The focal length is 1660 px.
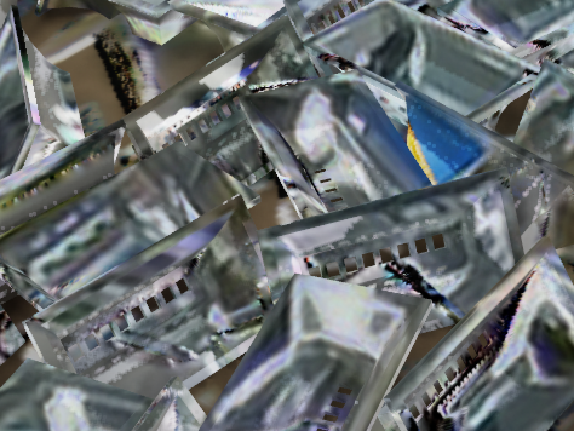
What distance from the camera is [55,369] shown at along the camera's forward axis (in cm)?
36.8

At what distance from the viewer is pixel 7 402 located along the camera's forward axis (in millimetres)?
363

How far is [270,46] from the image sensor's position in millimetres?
465

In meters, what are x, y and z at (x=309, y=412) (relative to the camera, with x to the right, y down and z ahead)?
(0.005, 0.045, 0.379)

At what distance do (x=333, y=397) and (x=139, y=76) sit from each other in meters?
0.155

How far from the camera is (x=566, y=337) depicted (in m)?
0.382

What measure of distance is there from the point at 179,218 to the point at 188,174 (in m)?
0.012

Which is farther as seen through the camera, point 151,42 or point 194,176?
point 151,42

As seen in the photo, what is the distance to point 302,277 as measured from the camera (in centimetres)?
38.7

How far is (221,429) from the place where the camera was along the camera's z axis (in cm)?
35.2

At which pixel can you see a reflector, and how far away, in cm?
(338, 317), 38.3 cm

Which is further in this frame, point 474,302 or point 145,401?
point 474,302

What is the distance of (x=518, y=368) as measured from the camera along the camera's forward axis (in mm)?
381

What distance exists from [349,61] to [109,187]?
0.265ft

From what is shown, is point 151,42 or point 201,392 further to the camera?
point 151,42

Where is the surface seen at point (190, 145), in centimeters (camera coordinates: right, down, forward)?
(-2.7, -1.9, 46.3)

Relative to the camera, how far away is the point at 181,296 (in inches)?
16.19

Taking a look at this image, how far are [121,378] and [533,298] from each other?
0.322 feet
